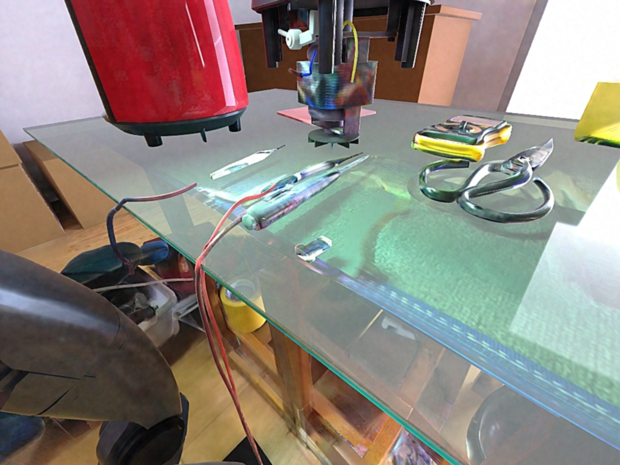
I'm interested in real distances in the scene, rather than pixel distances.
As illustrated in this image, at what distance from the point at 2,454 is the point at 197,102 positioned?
0.852 meters

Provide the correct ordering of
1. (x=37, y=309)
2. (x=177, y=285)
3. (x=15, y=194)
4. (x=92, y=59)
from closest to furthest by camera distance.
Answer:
(x=37, y=309)
(x=92, y=59)
(x=177, y=285)
(x=15, y=194)

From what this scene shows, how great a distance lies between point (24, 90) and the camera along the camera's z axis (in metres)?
1.421

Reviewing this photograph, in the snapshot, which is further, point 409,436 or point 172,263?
point 172,263

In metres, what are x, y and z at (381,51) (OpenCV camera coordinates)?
(0.378, -0.956, 1.392)

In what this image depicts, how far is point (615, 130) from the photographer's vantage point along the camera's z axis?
298 mm

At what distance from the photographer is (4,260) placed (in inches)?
8.08

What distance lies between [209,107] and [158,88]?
56 mm

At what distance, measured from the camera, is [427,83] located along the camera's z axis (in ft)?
4.544

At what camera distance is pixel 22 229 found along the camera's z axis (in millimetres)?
1241

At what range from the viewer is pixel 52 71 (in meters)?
1.470

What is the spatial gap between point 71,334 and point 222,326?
0.560m

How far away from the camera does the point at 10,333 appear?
7.43 inches

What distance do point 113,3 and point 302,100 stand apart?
0.199m

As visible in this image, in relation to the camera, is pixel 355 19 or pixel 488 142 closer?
pixel 488 142

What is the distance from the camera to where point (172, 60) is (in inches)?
11.27

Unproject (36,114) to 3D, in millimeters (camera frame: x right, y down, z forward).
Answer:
(-1541, -662, 1485)
